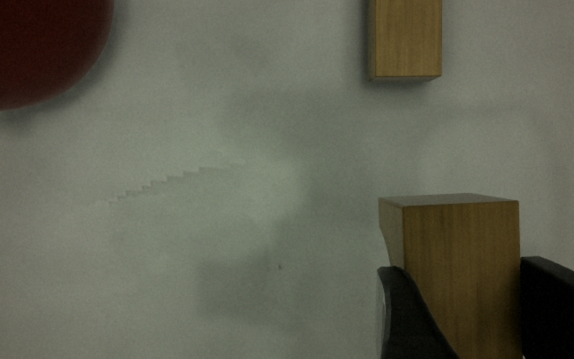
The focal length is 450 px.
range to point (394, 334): 7.8cm
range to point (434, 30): 18.1cm
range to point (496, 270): 11.0cm
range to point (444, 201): 11.5cm
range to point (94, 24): 15.7cm
